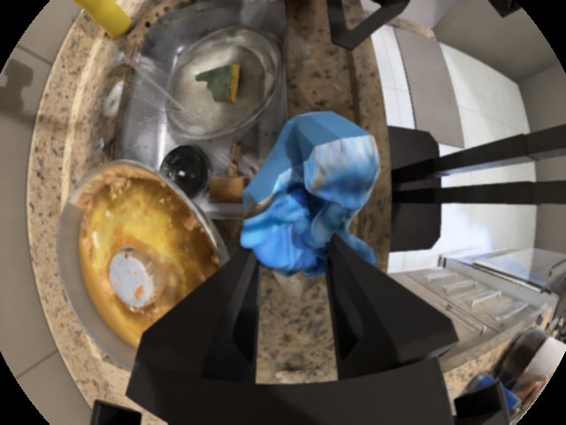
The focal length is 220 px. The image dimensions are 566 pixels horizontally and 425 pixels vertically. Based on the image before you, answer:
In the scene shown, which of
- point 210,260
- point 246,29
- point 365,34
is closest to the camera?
point 365,34

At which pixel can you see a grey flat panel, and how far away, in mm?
[445, 114], 1117 mm

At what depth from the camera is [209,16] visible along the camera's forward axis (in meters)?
0.340

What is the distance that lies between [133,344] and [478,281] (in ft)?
4.247

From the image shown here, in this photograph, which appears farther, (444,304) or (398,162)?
(398,162)

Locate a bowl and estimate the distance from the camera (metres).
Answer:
[209,119], 0.383 metres

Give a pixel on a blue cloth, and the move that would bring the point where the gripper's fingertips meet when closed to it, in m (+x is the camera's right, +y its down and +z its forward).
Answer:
(317, 161), offset (0.008, -0.032, -0.033)

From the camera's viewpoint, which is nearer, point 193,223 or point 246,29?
point 193,223

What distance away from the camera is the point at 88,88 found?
268 mm

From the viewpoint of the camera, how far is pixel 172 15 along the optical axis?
0.308m

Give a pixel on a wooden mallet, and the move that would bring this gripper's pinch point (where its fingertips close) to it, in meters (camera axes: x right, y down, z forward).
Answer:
[225, 187], offset (-0.111, -0.060, 0.283)

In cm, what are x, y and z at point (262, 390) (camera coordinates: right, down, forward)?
(-0.4, 3.3, 3.1)

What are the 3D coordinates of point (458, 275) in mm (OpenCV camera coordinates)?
(932, 336, 855)

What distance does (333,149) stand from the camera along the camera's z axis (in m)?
0.073

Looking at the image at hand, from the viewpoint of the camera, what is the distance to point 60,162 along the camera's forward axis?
0.256 m

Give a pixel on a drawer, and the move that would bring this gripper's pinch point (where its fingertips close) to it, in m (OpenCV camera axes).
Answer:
(423, 279), offset (0.697, 0.321, 0.784)

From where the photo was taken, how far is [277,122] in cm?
42.7

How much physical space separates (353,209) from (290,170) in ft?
0.111

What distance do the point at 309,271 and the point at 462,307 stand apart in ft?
2.755

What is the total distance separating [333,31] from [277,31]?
1.447 ft

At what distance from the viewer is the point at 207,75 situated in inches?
14.76

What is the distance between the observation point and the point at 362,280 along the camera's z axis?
0.060 metres
